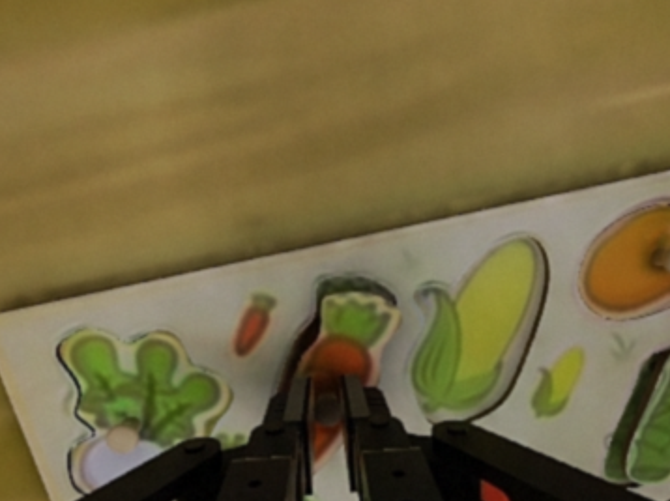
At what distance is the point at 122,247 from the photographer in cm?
16.0

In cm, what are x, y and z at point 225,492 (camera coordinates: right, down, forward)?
(-2.0, 4.4, 7.6)

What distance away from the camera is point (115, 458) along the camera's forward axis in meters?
0.161

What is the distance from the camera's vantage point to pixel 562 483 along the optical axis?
0.081m

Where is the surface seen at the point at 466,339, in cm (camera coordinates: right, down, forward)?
(5.3, 3.7, 17.4)

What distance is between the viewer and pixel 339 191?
0.166 m

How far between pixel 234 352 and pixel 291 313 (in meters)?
0.025

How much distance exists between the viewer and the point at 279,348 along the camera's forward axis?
163 millimetres

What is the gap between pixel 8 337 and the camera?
0.152 m

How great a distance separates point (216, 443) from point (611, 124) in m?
0.179

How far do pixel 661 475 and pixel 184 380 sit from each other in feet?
0.674

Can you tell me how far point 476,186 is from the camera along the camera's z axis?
0.564 feet

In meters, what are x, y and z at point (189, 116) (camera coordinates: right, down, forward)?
(-0.050, -0.044, 0.158)

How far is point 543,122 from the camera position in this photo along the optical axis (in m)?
0.172

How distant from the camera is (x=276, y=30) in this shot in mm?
158
